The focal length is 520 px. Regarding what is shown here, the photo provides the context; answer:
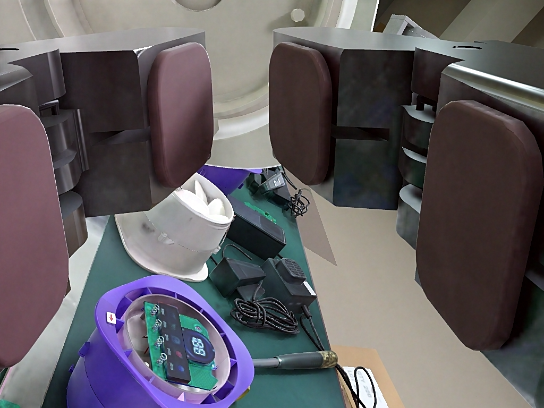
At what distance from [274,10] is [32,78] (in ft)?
0.52

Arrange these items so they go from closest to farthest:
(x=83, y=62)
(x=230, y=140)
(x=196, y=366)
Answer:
(x=83, y=62)
(x=230, y=140)
(x=196, y=366)

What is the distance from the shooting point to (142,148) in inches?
4.15

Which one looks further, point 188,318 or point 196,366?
point 188,318

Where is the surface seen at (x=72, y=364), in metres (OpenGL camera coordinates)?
(-0.187, -0.151, -0.493)

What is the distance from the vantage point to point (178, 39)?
11.6 centimetres

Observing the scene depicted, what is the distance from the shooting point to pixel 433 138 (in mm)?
72

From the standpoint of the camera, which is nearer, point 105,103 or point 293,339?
point 105,103

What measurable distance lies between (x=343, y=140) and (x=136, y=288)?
40.6cm

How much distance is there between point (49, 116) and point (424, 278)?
0.228ft

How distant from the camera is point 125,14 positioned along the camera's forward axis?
212 mm

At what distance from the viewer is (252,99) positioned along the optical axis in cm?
20.7

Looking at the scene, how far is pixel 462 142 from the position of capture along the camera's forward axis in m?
0.07

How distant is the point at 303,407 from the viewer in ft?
2.20

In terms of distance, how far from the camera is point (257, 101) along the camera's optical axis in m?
0.20

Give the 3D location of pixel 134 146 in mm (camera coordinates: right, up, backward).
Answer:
(-28, 11, -105)
